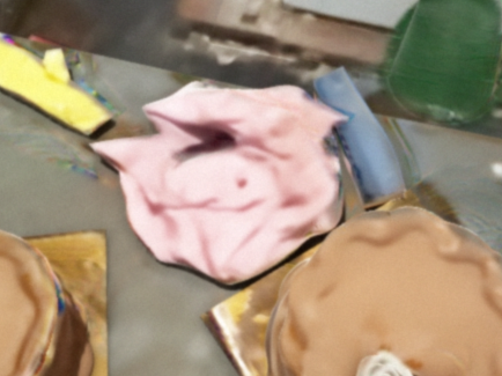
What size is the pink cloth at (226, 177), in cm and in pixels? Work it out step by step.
True size ≈ 16.6 cm
Opposite edges: (129, 225), (349, 117)
Size in the image = √((349 - 129)² + (225 - 117)²) = 245 px
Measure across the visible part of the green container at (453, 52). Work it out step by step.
True size ≈ 19.8 cm
Opposite edges: (401, 42), (500, 59)
Size in the image = √((500 - 401)² + (59 - 42)²) = 100 px
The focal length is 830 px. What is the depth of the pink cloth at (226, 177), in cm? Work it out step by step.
Depth = focal length × true size / size in the image = 830 × 16.6 / 245 = 56.2 cm
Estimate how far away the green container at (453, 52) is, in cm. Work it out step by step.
Depth = focal length × true size / size in the image = 830 × 19.8 / 100 = 164.3 cm
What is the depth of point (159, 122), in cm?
57.4
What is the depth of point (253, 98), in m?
0.555
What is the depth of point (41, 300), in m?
0.455
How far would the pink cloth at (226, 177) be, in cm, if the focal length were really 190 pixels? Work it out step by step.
Depth = focal length × true size / size in the image = 190 × 16.6 / 245 = 12.9 cm
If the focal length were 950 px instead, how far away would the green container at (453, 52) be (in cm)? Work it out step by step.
Depth = focal length × true size / size in the image = 950 × 19.8 / 100 = 188.1 cm
